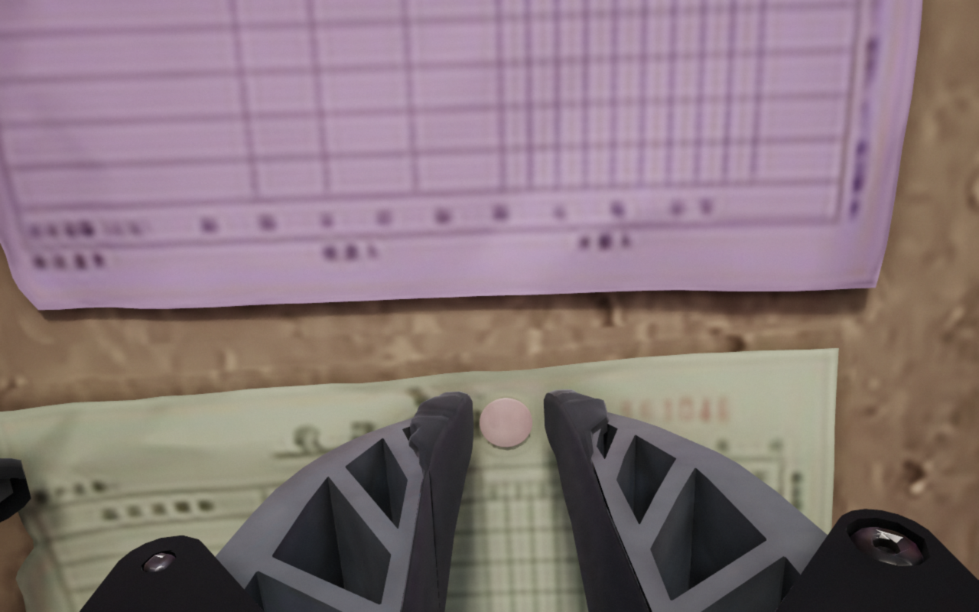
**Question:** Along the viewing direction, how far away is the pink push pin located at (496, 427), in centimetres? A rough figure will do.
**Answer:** around 13 cm

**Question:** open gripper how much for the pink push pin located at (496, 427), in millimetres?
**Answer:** around 10 mm

